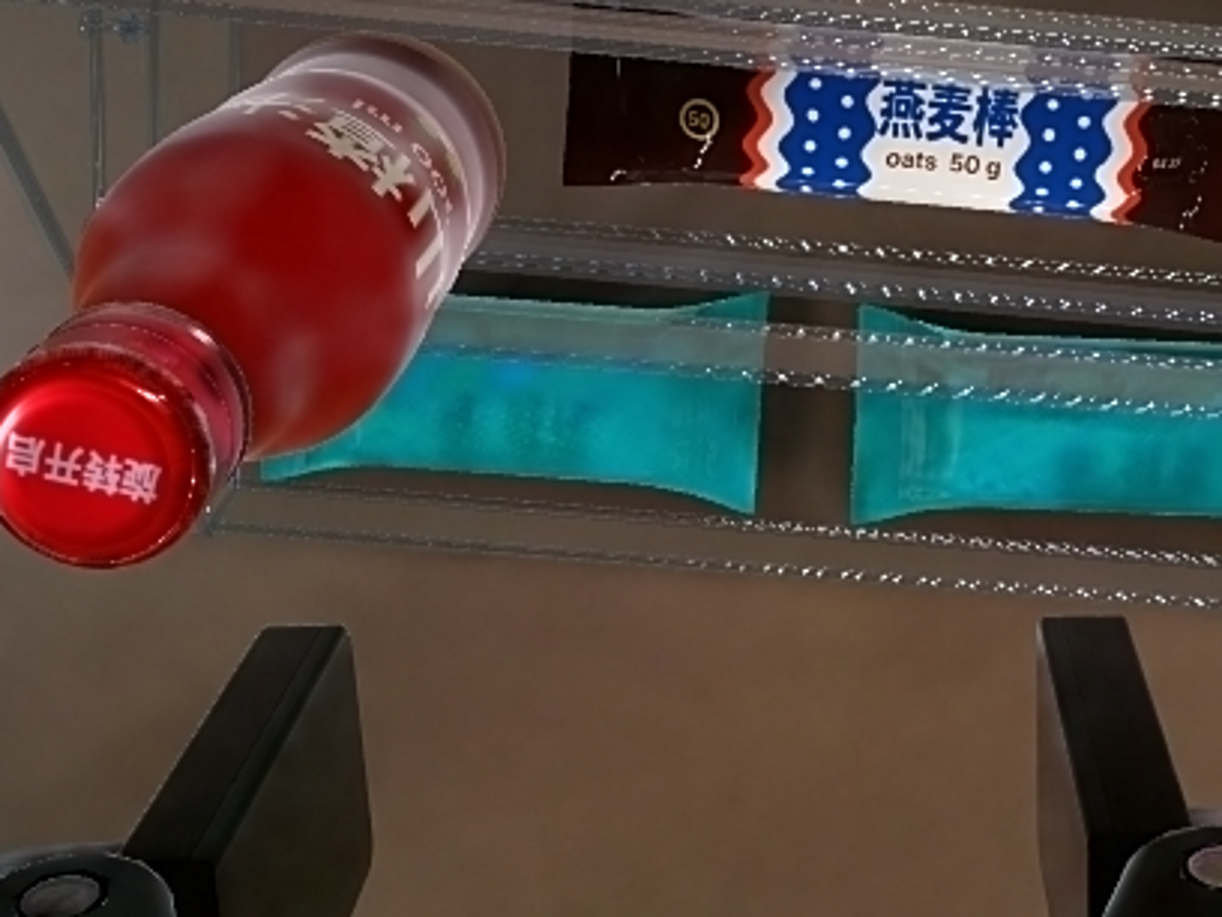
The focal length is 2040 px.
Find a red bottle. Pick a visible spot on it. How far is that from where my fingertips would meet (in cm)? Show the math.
Where the fingertips would meet: at (703, 722), depth ≈ 16.9 cm
Red bottle: at (357, 130), depth ≈ 32.5 cm
Forward = object depth − fingertip depth = 32.5 − 16.9 = 15.6 cm
Right of the fingertips ≈ -6.4 cm
Down from the fingertips ≈ -6.7 cm
Distance = √(forward² + right² + down²) = √(15.6² + (-6.4)² + (-6.7)²) = 18.1 cm
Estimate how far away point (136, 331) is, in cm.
24.7
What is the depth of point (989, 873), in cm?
55.5
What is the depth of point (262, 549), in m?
0.525
